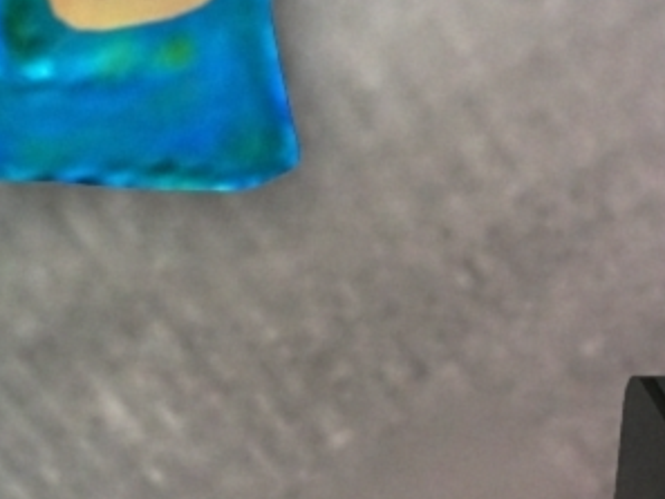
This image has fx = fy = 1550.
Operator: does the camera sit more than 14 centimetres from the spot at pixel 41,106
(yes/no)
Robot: yes
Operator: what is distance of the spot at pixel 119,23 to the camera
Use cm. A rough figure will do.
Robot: 24 centimetres
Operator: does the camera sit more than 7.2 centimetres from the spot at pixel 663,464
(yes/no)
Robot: yes
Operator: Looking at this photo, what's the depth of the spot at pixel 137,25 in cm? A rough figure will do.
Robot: 25 centimetres
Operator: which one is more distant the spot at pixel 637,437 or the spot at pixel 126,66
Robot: the spot at pixel 126,66
